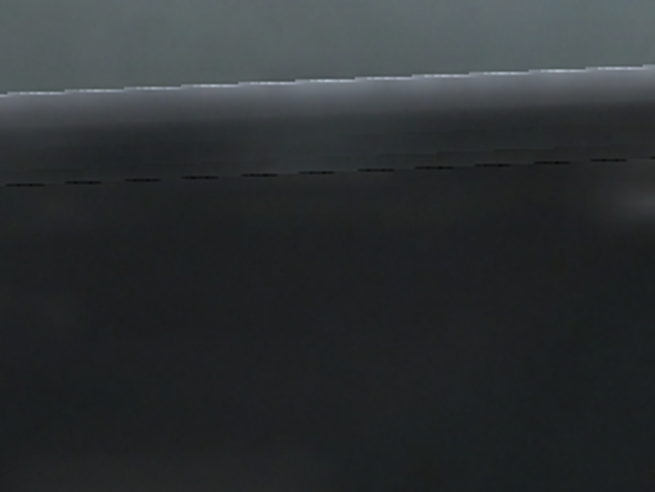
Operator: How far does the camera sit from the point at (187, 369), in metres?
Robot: 0.086m.
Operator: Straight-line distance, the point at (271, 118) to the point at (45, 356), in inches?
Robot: 0.7in.
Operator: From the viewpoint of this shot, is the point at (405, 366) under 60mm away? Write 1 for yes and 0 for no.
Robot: 0
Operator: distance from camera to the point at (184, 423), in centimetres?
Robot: 8.8cm.
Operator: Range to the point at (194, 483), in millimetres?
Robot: 90mm.
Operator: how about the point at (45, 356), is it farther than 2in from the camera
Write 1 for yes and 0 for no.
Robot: 1
